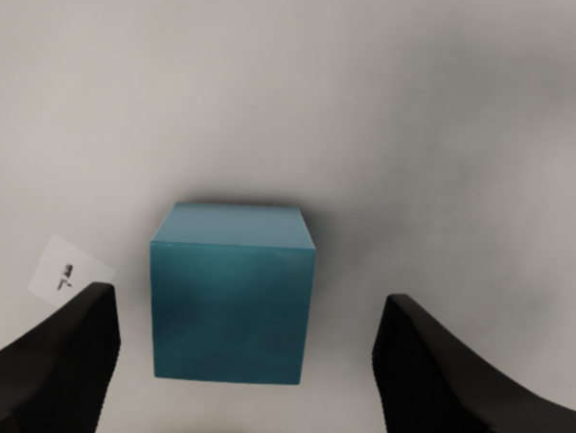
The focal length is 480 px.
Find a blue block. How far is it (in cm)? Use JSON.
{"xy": [222, 307], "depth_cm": 11.8}
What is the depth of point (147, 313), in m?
0.165
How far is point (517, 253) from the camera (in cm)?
15.1
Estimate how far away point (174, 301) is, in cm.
11.8
